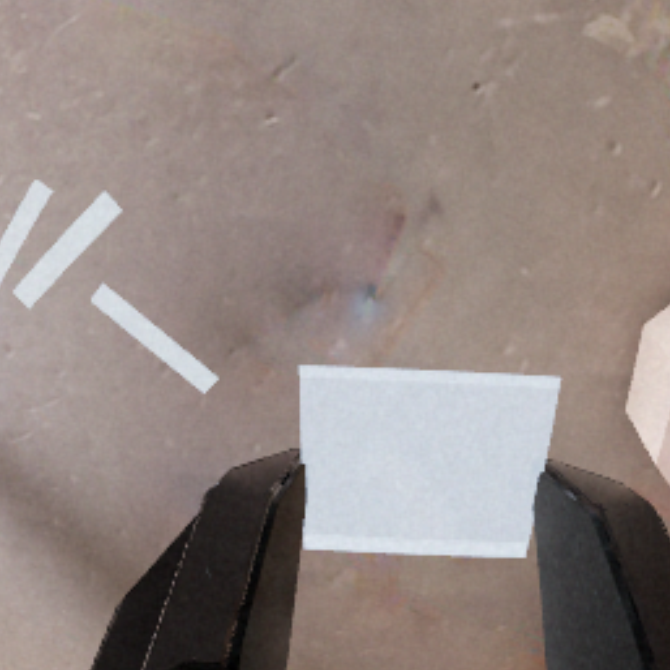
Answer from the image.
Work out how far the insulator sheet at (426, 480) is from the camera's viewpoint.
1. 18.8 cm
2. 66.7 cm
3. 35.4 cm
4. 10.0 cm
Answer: 4
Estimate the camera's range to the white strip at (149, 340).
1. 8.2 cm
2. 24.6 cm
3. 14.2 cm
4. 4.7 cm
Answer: 3
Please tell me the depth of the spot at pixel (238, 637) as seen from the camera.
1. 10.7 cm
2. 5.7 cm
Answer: 2
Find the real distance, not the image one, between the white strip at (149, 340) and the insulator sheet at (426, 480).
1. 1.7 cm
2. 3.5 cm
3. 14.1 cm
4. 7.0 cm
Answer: 4
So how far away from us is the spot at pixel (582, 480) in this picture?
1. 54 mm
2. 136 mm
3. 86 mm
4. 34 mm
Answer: 3
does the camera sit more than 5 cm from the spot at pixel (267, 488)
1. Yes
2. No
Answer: 1
